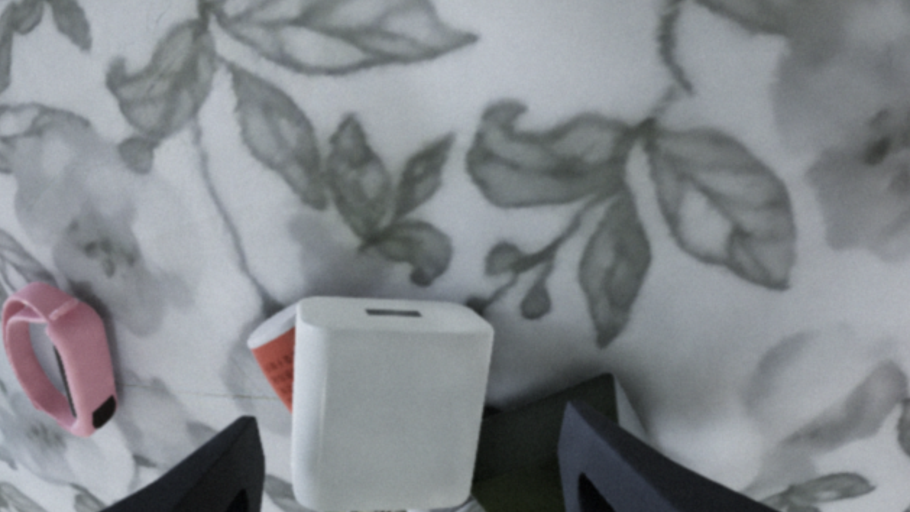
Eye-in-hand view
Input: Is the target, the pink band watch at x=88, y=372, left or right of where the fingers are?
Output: left
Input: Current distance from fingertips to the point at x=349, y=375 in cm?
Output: 1.7
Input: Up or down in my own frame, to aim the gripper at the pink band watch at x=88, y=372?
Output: down
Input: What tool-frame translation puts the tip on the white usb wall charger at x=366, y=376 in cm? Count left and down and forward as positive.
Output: [0.8, -1.0, 0.6]
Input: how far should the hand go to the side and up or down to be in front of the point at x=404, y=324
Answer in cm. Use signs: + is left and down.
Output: [0.1, -1.7]
